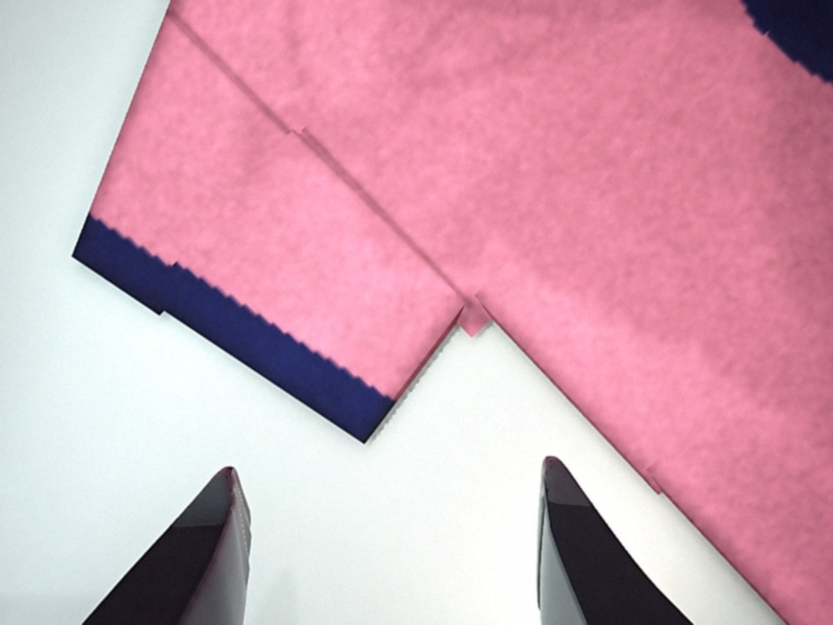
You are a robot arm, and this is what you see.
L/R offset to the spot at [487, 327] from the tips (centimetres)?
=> Measured sideways from the fingers, the position of the spot at [487, 327] is 1.7 centimetres to the right.
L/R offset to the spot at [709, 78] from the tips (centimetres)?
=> Measured sideways from the fingers, the position of the spot at [709, 78] is 7.7 centimetres to the right.
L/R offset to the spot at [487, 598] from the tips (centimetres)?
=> Measured sideways from the fingers, the position of the spot at [487, 598] is 1.5 centimetres to the right.
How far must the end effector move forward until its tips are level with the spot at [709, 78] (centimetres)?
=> Along where the gripper points, the separation between its tips and the spot at [709, 78] is 15.4 centimetres.
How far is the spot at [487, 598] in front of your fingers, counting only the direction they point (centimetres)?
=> In the gripper's forward direction, the gap from the tips to the spot at [487, 598] measures 9.4 centimetres.
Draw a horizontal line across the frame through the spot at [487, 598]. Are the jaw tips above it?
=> Yes.
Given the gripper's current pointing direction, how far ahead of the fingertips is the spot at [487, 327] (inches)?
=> Looking down the gripper's axis, the fingertips are behind the spot at [487, 327] by 5.3 inches.
